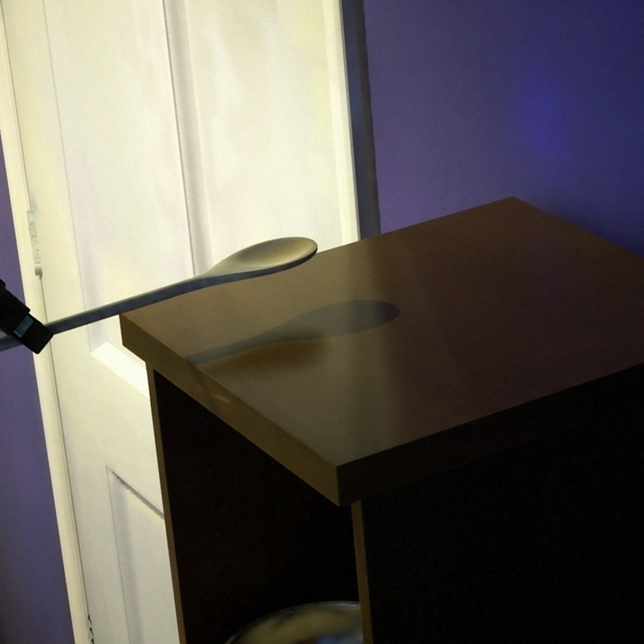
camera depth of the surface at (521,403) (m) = 1.7
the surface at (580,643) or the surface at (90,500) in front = surface at (580,643)
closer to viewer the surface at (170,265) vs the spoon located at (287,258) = spoon located at (287,258)
